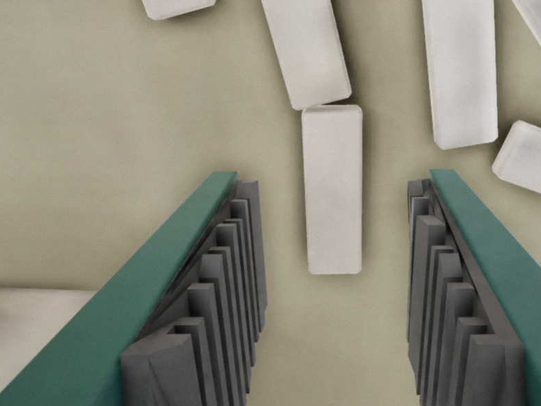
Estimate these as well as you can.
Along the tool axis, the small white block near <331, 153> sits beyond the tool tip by 1.1 cm.
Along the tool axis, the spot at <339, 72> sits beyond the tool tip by 1.1 cm.
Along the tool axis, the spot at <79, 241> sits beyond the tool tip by 1.6 cm.
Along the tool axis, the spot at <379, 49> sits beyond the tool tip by 1.6 cm.
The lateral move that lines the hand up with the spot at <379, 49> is 0.8 cm to the right.
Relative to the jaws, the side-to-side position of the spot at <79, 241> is 5.2 cm to the left.
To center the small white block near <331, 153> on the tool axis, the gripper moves 0.0 cm to the left and 1.2 cm up.
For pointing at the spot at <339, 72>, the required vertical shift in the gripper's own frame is up.
